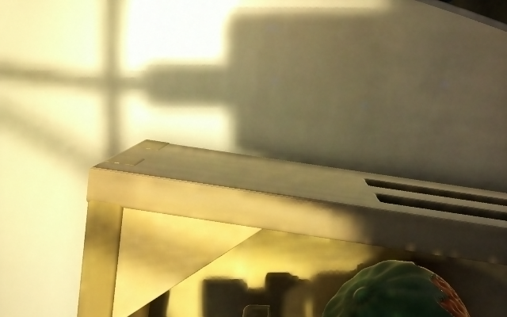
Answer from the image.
For the fingertips to meet pixel (59, 38), what sideways, vertical and forward/back shift is required, in inches?
Move the gripper 4.0 inches to the left, 3.2 inches up and 1.2 inches forward.
For the fingertips to meet pixel (288, 9), what sideways, vertical and forward/back shift is required, in inches?
Move the gripper 1.2 inches to the left, 3.5 inches up and 1.2 inches forward.
For the fingertips to meet pixel (410, 77), what sideways, vertical and forward/back shift is required, in inches?
Move the gripper 0.3 inches to the right, 2.7 inches up and 1.2 inches forward.
